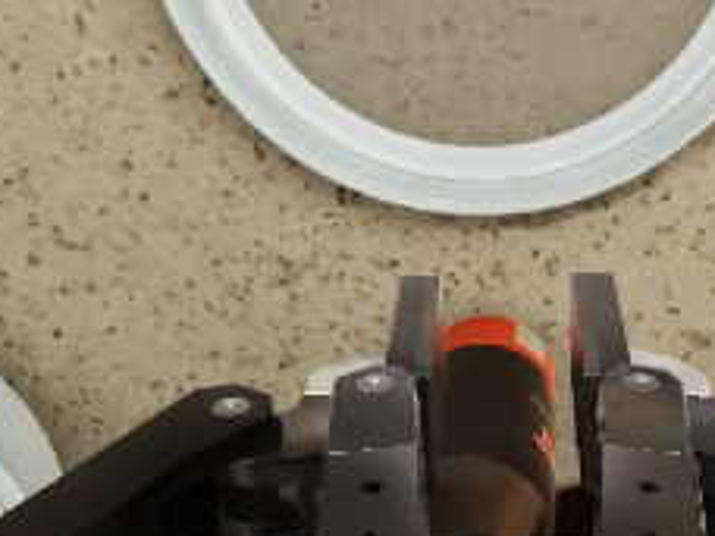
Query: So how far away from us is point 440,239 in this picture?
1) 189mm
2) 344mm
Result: 2
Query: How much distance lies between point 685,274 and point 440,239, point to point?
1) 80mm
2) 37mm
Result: 1
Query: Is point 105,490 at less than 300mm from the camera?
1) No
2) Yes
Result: 2
